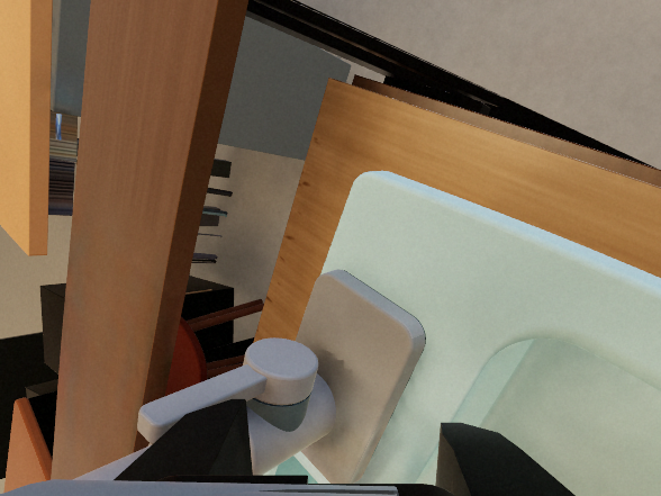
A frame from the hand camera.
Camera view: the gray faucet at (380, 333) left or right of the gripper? That's right.
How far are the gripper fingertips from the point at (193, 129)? approx 16.5 centimetres
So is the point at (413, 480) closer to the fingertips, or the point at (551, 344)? closer: the point at (413, 480)
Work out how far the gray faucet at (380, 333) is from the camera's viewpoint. About 13.7 centimetres from the camera.
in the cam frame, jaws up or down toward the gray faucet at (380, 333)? Should be up.
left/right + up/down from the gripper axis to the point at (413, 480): Move the gripper 2.4 centimetres to the right and 4.2 centimetres down.
